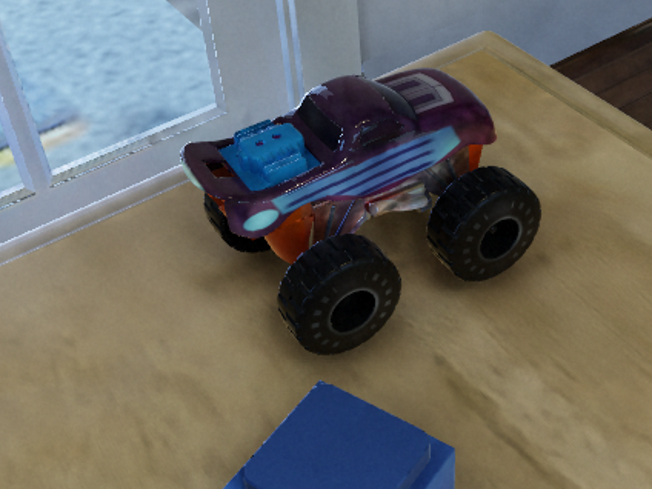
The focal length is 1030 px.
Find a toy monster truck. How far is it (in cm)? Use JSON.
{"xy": [415, 129], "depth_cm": 22.7}
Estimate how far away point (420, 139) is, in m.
0.23
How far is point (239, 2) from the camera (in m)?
1.48
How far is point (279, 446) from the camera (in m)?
0.19
